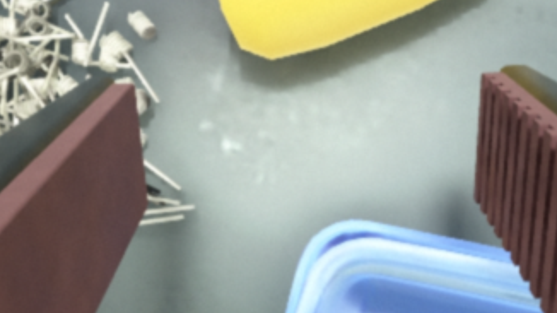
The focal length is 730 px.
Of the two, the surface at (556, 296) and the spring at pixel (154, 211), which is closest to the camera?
The surface at (556, 296).

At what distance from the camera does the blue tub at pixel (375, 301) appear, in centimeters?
About 14.3 cm.

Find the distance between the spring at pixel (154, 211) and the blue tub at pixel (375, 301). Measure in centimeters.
About 4.8 cm.

